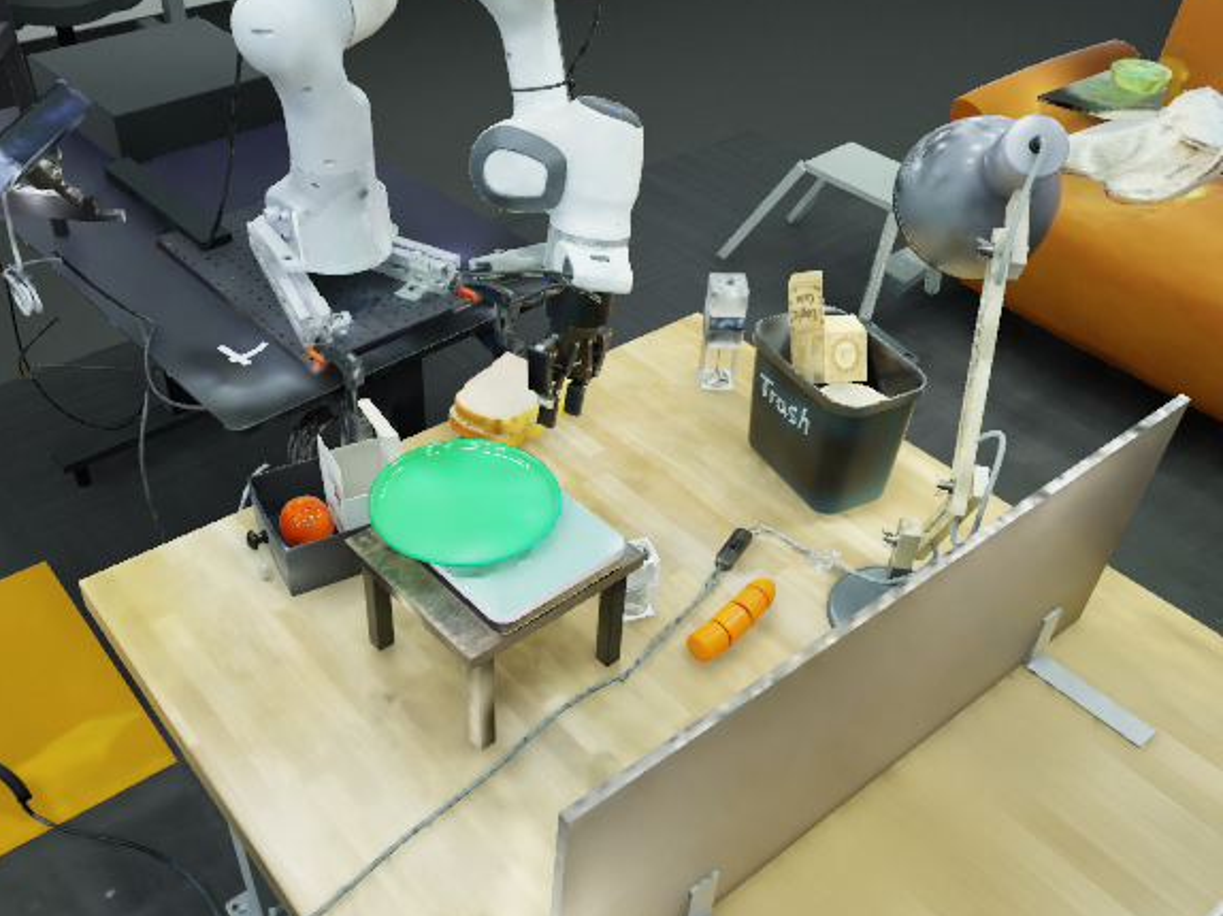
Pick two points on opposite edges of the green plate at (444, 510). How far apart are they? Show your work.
Real span ≈ 17.9 cm
Opposite edges: (366, 502), (561, 502)
Span in the image = 561 - 366 = 195 px
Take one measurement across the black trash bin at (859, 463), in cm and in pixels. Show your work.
Real span ≈ 18.9 cm
Opposite edges: (750, 408), (909, 422)
Span in the image = sqrt((909 - 750)^2 + (422 - 408)^2) = 160 px
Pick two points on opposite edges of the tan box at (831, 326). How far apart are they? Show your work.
Real span ≈ 7.8 cm
Opposite edges: (790, 328), (860, 325)
Span in the image = sqrt((860 - 790)^2 + (328 - 325)^2) = 70 px
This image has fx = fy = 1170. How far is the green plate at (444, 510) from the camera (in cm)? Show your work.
Depth = focal length * real span / span in the image = 1170 * 17.9 / 195 = 107.4 cm
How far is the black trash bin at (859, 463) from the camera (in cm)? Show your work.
Depth = focal length * real span / span in the image = 1170 * 18.9 / 160 = 138.2 cm
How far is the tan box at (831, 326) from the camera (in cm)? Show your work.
Depth = focal length * real span / span in the image = 1170 * 7.8 / 70 = 130.4 cm
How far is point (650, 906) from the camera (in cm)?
86.8
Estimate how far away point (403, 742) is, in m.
1.09
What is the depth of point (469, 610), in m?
1.02
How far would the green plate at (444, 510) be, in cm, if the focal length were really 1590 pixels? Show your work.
Depth = focal length * real span / span in the image = 1590 * 17.9 / 195 = 146.0 cm
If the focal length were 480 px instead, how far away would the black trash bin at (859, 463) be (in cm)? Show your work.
Depth = focal length * real span / span in the image = 480 * 18.9 / 160 = 56.7 cm
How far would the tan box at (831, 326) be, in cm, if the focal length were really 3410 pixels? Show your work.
Depth = focal length * real span / span in the image = 3410 * 7.8 / 70 = 380.0 cm
